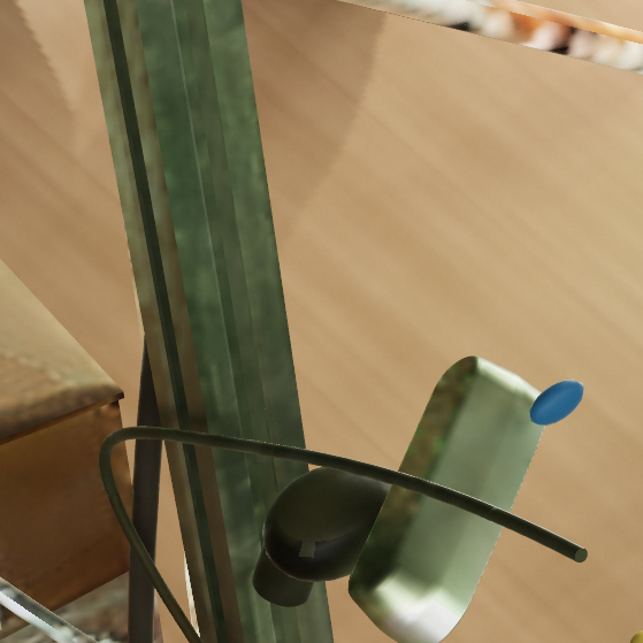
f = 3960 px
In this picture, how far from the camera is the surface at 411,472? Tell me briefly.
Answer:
Approximately 104.4 centimeters.
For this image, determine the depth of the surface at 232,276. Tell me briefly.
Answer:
Close to 105.3 centimeters.
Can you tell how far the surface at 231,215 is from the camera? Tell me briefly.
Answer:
The camera is 103.6 centimeters from the surface at 231,215.
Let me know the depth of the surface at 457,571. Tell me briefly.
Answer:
102.4 centimeters or so.
